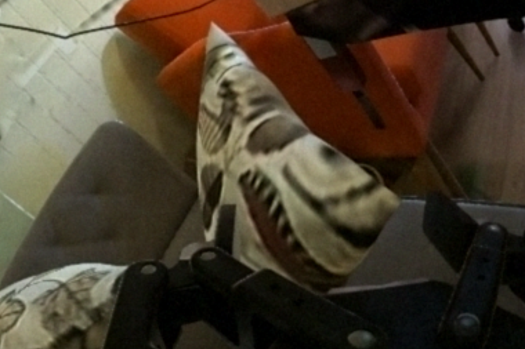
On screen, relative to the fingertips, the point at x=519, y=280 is lower.
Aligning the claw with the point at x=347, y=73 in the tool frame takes 7.2 cm to the right and 4.0 cm up.
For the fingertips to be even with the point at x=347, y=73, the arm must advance 26.0 cm.
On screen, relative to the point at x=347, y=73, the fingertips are lower.
